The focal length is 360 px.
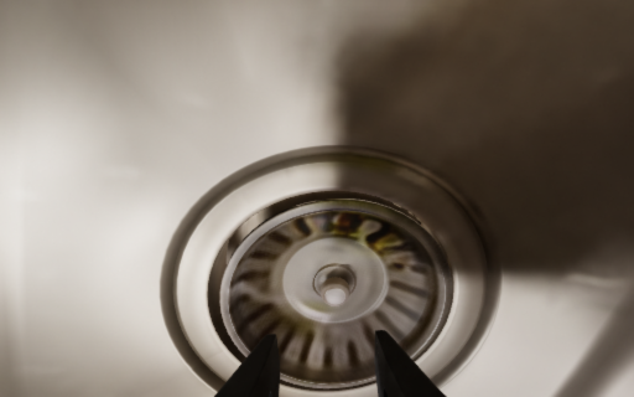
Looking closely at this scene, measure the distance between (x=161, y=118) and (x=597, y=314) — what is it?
0.146 meters

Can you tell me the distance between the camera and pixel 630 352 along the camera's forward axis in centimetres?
11.9

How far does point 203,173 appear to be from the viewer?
10.2cm

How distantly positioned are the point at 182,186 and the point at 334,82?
0.052 meters

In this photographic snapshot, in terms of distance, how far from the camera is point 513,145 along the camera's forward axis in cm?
9.9

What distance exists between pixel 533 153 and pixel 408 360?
6.6cm

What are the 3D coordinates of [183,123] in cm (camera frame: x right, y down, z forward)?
(-3.5, -2.0, 9.5)

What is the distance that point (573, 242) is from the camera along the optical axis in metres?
0.110

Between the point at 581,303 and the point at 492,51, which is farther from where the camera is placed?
the point at 581,303

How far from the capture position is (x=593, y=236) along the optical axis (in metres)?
0.108

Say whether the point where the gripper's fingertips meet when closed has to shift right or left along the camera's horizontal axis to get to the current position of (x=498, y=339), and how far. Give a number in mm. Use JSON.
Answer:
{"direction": "right", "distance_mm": 63}

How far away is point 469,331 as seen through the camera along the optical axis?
132 millimetres

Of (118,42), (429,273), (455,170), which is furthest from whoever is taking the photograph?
(429,273)

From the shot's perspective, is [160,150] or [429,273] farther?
[429,273]

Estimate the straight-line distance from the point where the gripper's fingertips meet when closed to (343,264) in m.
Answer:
0.040

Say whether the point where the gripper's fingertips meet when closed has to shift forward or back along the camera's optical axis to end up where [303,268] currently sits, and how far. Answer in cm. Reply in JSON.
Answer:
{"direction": "forward", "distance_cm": 3.5}

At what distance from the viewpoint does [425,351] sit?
137mm

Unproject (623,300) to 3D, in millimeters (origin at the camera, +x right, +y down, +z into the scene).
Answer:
(97, 32, 113)

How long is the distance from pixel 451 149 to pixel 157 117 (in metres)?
0.080

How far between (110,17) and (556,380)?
17.5cm

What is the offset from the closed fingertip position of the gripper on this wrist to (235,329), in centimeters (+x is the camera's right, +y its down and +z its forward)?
(-3.3, 0.4, 2.8)

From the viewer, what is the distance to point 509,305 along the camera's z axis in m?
0.124

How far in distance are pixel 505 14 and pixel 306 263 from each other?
9.9 centimetres

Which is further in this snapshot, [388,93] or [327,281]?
[327,281]

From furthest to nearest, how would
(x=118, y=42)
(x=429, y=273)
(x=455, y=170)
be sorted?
(x=429, y=273) → (x=455, y=170) → (x=118, y=42)

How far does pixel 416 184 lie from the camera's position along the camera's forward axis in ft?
0.356

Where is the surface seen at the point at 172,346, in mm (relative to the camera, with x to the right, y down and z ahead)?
(-52, 53, 129)
